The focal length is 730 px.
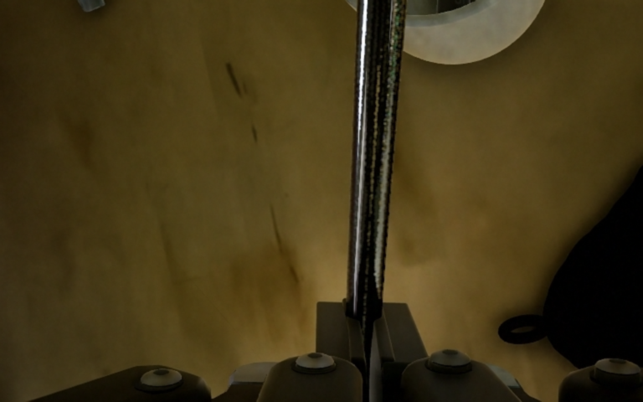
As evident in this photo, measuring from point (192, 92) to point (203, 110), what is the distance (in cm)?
1.1

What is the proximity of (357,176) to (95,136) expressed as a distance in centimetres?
32.0

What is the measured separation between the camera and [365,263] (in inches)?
4.37

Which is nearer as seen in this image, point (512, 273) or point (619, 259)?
point (619, 259)

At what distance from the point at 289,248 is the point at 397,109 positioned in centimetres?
26.5

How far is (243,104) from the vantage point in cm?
36.7

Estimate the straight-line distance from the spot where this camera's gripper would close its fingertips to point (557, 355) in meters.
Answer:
0.208

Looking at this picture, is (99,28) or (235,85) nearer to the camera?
(235,85)

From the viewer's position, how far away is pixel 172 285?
14.82 inches

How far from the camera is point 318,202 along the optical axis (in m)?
0.353

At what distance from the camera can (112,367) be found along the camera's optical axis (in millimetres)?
386

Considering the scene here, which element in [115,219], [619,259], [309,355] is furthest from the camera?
[115,219]

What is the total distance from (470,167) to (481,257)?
41 millimetres

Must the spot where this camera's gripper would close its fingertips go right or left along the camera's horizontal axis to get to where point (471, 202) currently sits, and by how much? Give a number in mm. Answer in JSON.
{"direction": "right", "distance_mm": 60}

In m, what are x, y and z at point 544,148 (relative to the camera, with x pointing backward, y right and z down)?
(-0.322, 0.098, -0.023)

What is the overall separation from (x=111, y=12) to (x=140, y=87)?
4.5cm

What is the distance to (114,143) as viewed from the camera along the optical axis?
1.279 ft

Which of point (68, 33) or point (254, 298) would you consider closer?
point (254, 298)

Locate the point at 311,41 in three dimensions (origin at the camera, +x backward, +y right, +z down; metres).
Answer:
(-0.357, -0.005, -0.078)

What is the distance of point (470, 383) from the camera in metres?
0.084

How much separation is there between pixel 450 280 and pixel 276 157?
10.3cm

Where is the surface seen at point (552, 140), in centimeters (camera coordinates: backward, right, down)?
(-32.1, 10.1, -2.7)

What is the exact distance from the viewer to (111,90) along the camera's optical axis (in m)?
0.391

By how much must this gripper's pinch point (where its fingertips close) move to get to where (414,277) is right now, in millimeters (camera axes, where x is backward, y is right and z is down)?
(-202, 35, 6)

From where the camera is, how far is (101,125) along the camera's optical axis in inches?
15.45

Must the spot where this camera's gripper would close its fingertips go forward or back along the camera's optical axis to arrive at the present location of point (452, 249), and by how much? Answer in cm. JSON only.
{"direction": "forward", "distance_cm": 19.7}

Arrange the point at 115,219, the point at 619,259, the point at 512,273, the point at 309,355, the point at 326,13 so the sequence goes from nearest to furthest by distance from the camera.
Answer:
the point at 309,355 < the point at 619,259 < the point at 512,273 < the point at 326,13 < the point at 115,219
